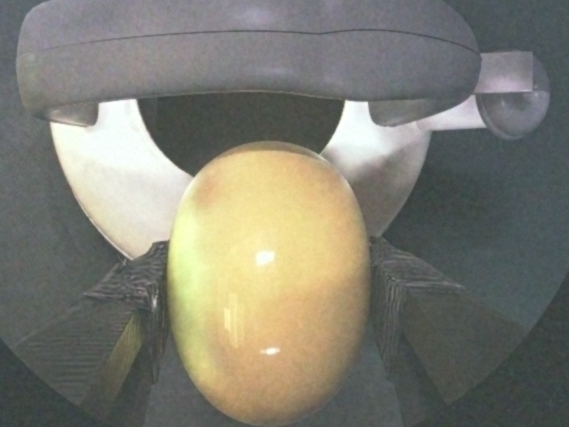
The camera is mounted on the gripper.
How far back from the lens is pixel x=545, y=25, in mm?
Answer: Depth: 253 mm.
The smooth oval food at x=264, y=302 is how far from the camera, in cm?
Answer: It's roughly 12.9 cm from the lens.
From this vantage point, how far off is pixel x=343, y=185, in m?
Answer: That's 0.147 m.
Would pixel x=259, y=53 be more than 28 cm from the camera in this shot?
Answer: no
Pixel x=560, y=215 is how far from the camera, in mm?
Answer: 255 mm, roughly.
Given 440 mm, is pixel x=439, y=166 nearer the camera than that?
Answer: yes
